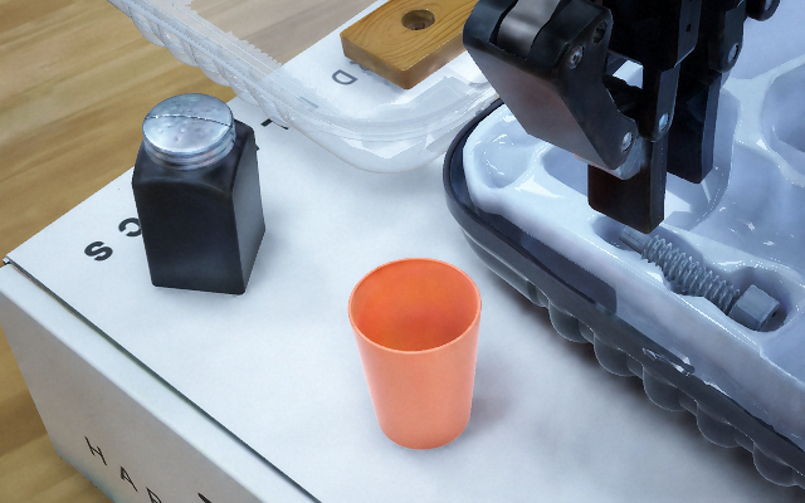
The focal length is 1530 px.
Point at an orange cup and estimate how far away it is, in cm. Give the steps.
Position in the image: (430, 343)
Edge pixels: (401, 259), (451, 441)
Size in pixels = √((451 − 401)² + (441 − 259)²) = 189 px
Actual size ≈ 6.1 cm
Distance = focal length × actual size ÷ size in pixels = 1530 × 6.1 ÷ 189 = 49.4 cm
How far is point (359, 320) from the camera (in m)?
0.47
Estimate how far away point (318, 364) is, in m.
0.52
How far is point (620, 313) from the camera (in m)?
0.47
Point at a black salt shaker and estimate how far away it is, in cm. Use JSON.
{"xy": [208, 182], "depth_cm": 50.3}
